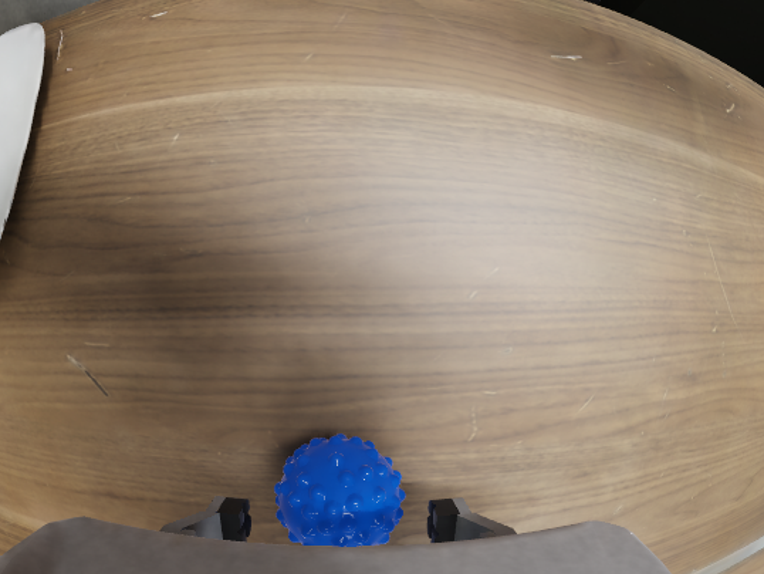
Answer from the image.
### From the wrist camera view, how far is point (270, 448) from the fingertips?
61mm

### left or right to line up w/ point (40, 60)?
left

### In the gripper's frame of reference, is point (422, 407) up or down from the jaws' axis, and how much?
37mm up

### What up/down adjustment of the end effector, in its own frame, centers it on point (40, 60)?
260mm up

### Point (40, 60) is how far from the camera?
175mm

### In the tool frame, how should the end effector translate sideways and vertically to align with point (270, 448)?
37mm left, then 13mm up

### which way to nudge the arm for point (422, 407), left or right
right

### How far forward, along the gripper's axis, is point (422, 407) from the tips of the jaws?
46mm

